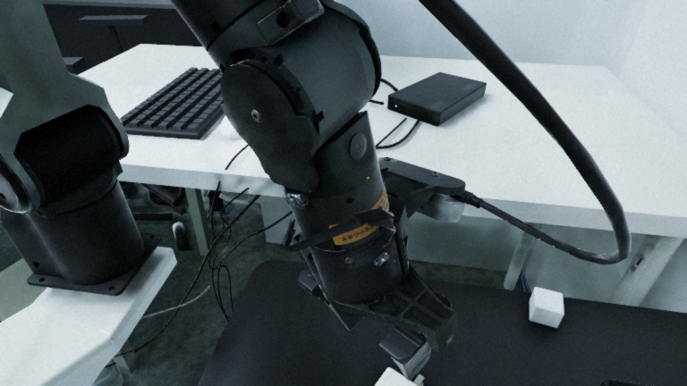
Relative to the camera, the white cube @ (550,315) sits at a depth of forty-seven centimetres.
The estimated depth of the point at (461,22) from the camera is eight centimetres.
Judging by eye, the small computer @ (451,97) is seventy-three centimetres from the camera.
Relative to the camera, the point at (476,310) sits at a depth of fifty centimetres.
The straight-line distance between the small computer @ (451,97) and the white cube @ (550,315) is forty-one centimetres.
Of the point at (0,6) and the point at (455,125), the one sitting further away is the point at (455,125).
The estimated distance from the point at (0,6) to the point at (183,58) is eighty-two centimetres.
